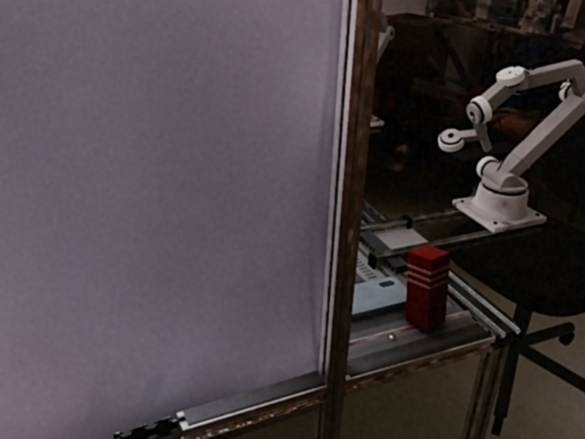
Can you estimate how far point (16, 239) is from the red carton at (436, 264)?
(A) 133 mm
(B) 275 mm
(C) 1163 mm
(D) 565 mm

D

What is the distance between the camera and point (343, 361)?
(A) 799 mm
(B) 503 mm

A

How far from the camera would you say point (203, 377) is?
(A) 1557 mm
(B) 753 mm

B

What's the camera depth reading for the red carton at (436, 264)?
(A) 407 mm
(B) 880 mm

B

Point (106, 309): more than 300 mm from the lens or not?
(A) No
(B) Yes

B

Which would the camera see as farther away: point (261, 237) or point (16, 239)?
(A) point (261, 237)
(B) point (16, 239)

A

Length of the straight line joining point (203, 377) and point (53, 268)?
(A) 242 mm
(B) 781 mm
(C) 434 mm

A

